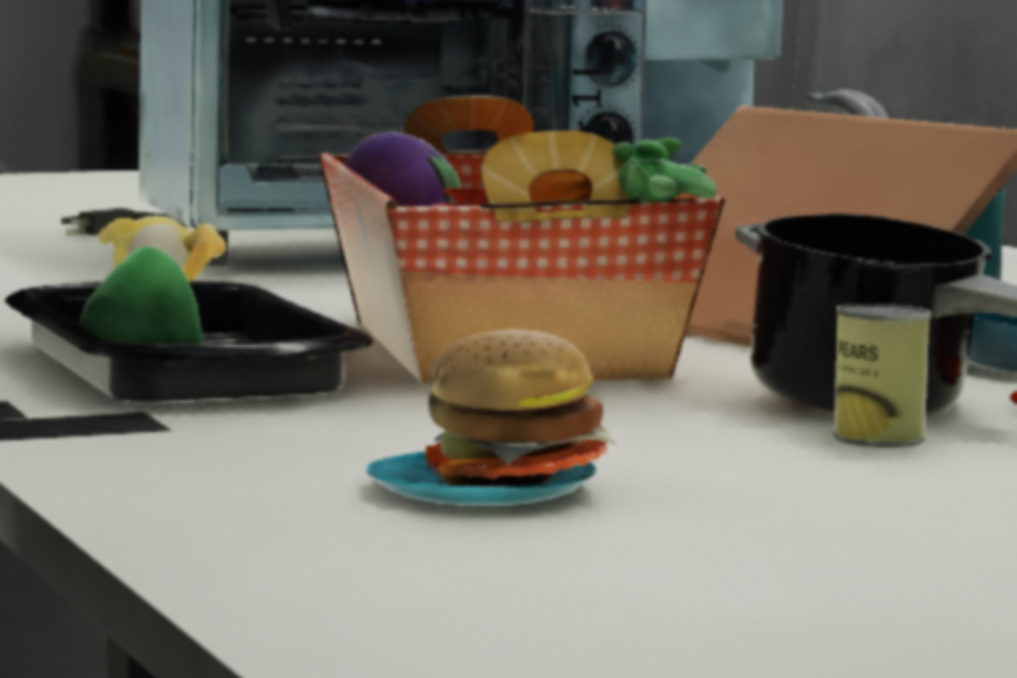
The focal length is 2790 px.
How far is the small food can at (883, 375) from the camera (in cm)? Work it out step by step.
Real size ≈ 4.2 cm
Opposite edges: (836, 374), (927, 377)
Apparent size = √((927 - 836)² + (377 - 374)²) = 91 px
Depth = focal length × real size / apparent size = 2790 × 4.2 / 91 = 128.8 cm
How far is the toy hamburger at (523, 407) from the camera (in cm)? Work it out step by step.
Real size ≈ 7.4 cm
Opposite edges: (428, 407), (602, 407)
Apparent size = 602 - 428 = 174 px
Depth = focal length × real size / apparent size = 2790 × 7.4 / 174 = 118.7 cm
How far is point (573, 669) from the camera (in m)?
0.931
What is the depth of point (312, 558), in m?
1.083
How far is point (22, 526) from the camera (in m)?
1.181
